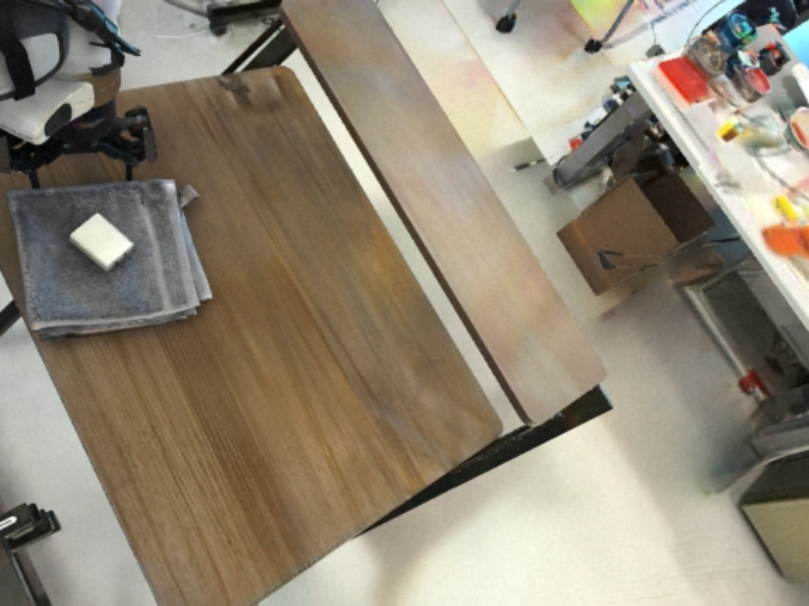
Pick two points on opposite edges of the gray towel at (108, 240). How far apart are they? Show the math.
Real span ≈ 17.3 cm
Endpoints: (101, 183), (120, 332)
Apparent span = √((120 - 101)² + (332 - 183)²) = 150 px
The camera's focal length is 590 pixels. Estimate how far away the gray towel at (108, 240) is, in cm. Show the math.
Distance from the camera = focal length · real span / apparent span = 590 · 17.3 / 150 = 68.0 cm
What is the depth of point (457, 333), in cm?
168.5
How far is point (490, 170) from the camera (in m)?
1.995
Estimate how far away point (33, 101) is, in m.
0.485
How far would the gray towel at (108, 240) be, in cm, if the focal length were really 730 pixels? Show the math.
Distance from the camera = focal length · real span / apparent span = 730 · 17.3 / 150 = 84.2 cm
